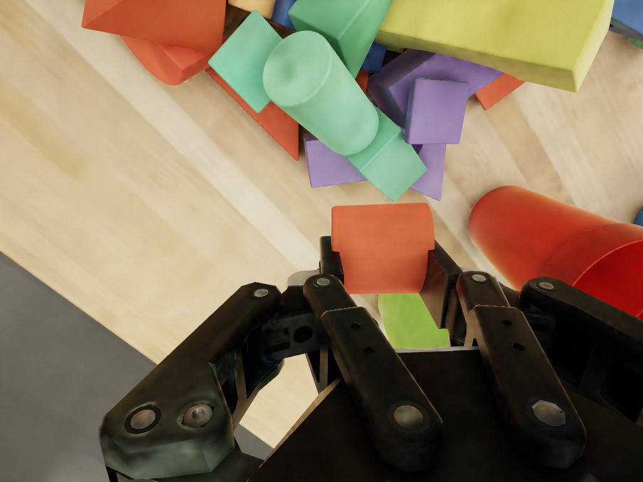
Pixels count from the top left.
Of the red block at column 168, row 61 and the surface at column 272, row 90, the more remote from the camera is the red block at column 168, row 61.
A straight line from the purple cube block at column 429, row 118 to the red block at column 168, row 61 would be 15.6 cm long.
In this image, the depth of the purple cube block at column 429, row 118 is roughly 23.2 cm.
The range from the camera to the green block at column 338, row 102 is 19.6 cm.
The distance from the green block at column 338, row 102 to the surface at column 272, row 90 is 3.3 cm.
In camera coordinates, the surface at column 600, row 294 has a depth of 29.1 cm.
